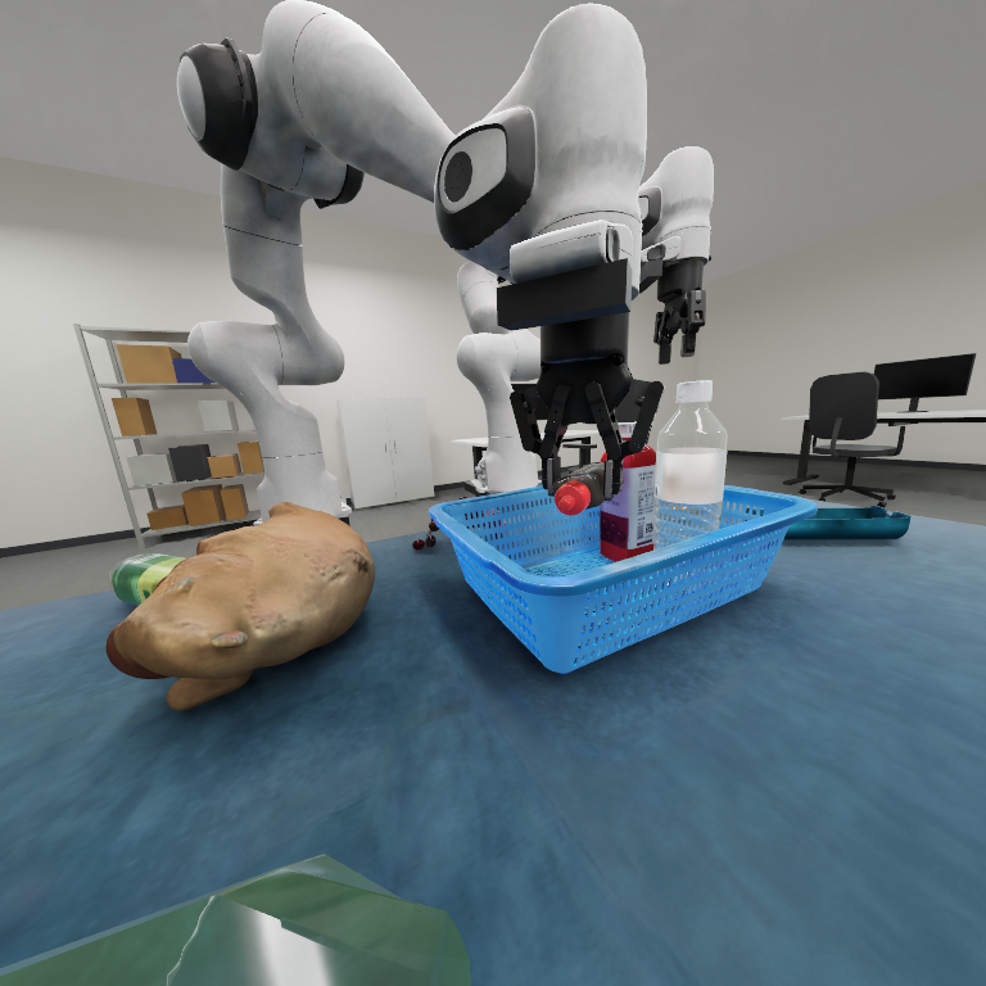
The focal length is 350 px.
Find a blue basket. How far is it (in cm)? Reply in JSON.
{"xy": [556, 610], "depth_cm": 23.6}
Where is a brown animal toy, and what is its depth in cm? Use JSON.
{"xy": [200, 614], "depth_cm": 22.2}
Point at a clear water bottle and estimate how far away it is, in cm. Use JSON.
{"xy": [690, 435], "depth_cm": 34.0}
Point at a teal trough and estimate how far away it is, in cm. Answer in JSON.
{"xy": [844, 527], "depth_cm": 48.4}
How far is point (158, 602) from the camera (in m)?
0.22
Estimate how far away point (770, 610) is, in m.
0.35
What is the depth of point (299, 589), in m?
0.27
